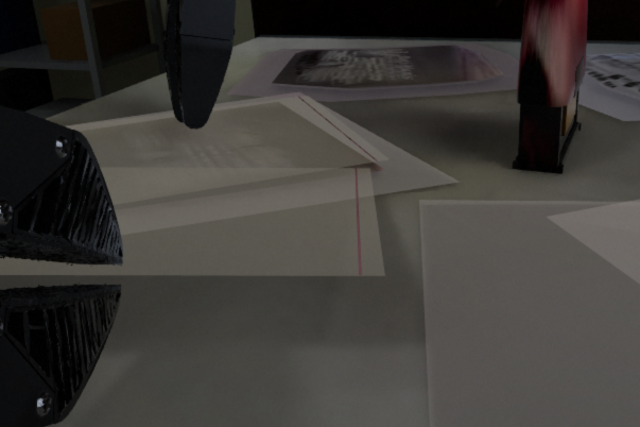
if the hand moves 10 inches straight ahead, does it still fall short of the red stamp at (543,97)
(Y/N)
N

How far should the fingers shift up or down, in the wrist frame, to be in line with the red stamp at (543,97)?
up: 3.3 inches

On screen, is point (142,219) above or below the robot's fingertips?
above

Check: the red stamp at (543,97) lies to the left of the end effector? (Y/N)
N

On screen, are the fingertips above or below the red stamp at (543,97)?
below

